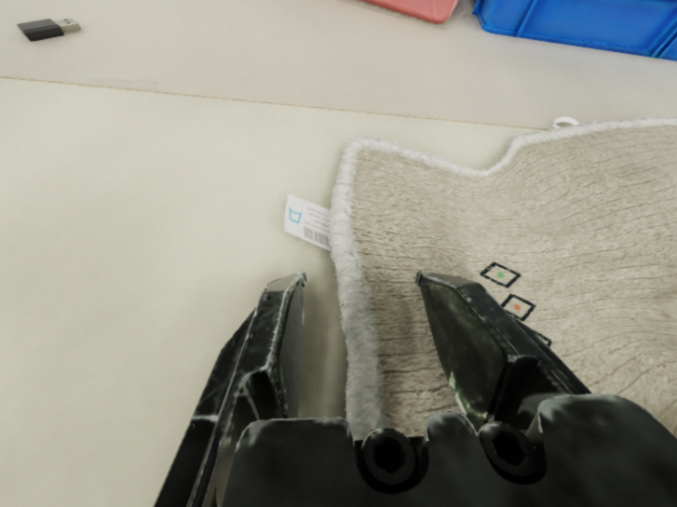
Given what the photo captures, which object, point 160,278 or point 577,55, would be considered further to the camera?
point 577,55

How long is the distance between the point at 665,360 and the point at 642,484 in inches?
4.83

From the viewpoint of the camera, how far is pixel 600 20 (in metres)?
0.283

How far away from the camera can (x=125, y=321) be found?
0.105 m

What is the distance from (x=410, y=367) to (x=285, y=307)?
0.170 feet

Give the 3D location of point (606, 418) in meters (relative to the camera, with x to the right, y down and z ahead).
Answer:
(0.025, 0.015, 0.025)

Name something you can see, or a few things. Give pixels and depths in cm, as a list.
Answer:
- small black usb stick (49,30): 21.9 cm

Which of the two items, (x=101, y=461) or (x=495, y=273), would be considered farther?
(x=495, y=273)

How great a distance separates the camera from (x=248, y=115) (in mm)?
185

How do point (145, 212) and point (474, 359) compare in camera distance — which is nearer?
point (474, 359)

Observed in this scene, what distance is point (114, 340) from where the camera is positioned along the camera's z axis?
0.330 ft

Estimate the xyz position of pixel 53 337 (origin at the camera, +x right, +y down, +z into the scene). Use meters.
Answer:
(-0.100, 0.029, 0.100)

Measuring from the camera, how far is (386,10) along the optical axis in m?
0.319

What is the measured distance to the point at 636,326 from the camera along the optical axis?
0.349 ft

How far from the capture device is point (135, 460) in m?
0.082

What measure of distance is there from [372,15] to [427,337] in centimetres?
35.4

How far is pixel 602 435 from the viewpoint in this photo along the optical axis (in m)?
0.024

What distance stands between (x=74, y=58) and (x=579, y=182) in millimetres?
340
